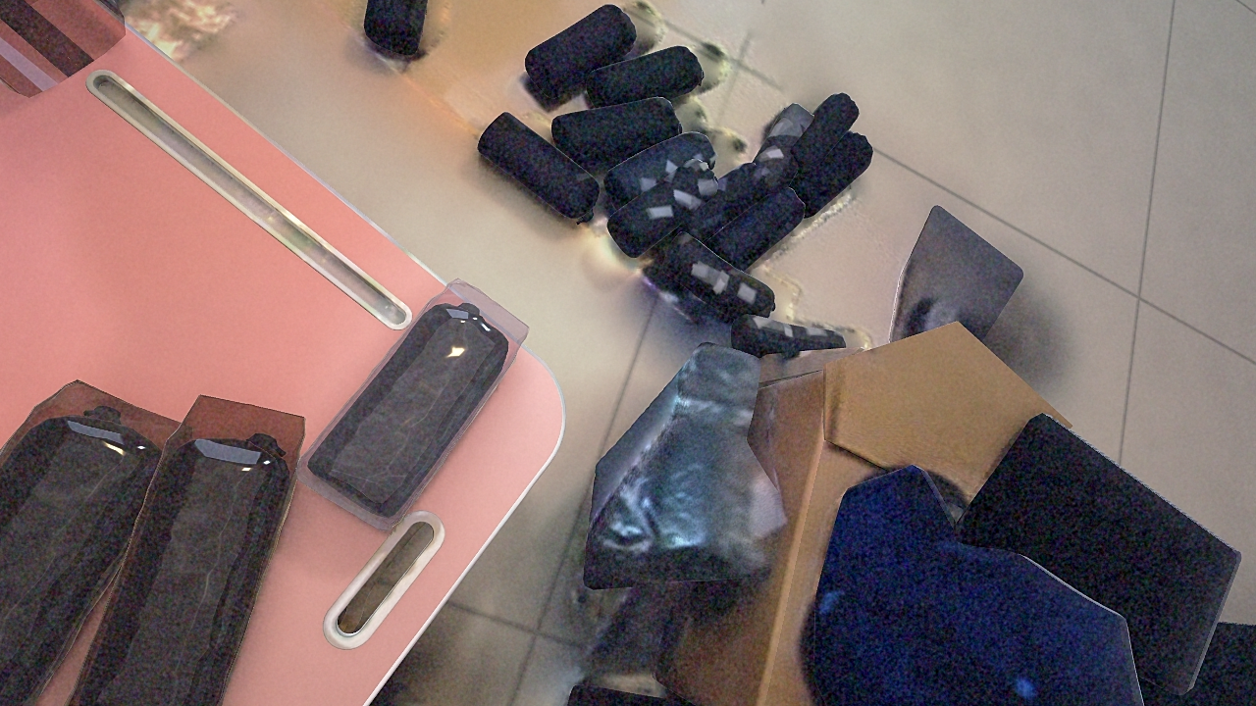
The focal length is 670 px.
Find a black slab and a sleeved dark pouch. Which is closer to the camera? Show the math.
Black slab: at (1135, 560), depth ≈ 69.1 cm
Sleeved dark pouch: at (452, 356), depth ≈ 47.5 cm
Depths: 47.5 < 69.1
Closer: sleeved dark pouch
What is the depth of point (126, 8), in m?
0.748
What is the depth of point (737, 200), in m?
0.886
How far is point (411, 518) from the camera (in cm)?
49.8
